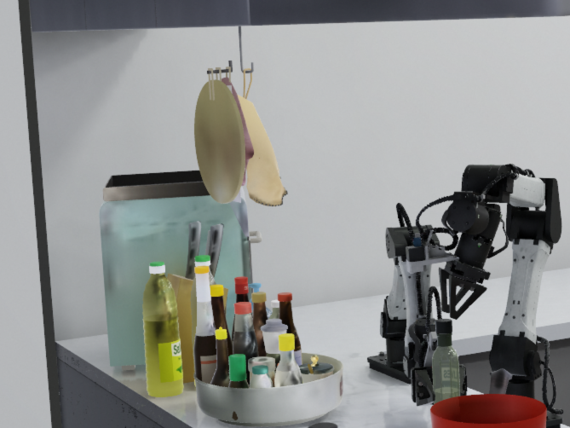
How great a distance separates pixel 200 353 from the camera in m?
3.046

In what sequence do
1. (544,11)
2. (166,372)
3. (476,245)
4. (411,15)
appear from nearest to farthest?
(544,11) → (411,15) → (476,245) → (166,372)

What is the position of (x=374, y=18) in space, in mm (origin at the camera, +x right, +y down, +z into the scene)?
(125, -273, 2144)

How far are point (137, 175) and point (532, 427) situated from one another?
1525 mm

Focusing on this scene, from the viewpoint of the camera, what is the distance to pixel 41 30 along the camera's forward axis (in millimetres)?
3679

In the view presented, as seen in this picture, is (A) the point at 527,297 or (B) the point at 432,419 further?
(A) the point at 527,297

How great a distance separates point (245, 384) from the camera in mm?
2959

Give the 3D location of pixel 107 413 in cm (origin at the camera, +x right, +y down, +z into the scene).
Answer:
(-40.9, 45.9, 351.2)

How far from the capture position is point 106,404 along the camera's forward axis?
351.1 cm

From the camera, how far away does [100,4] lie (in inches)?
127.84

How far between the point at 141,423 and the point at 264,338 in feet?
1.367

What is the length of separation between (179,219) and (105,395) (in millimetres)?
449

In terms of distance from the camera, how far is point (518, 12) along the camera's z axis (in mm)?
1819

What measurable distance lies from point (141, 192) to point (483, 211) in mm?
998

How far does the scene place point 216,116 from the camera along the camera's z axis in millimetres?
2739

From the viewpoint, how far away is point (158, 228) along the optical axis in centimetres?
344.1

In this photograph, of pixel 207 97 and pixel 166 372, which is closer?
pixel 207 97

